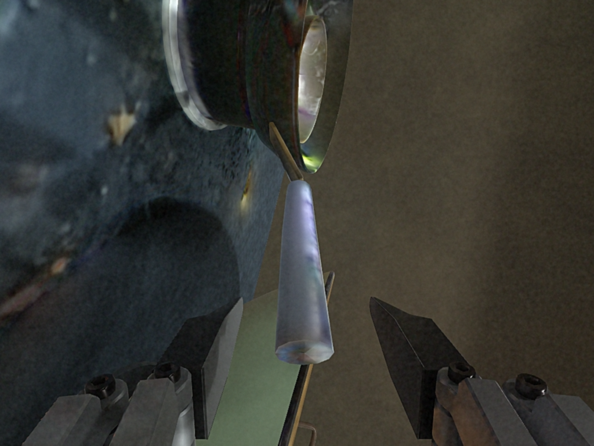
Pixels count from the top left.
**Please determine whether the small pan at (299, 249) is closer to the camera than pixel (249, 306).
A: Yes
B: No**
A

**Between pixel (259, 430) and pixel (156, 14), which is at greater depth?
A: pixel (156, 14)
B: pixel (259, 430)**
A

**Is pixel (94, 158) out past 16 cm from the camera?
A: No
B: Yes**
B

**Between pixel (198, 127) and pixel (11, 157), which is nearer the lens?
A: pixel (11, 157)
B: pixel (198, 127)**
A

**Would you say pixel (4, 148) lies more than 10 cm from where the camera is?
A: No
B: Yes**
B

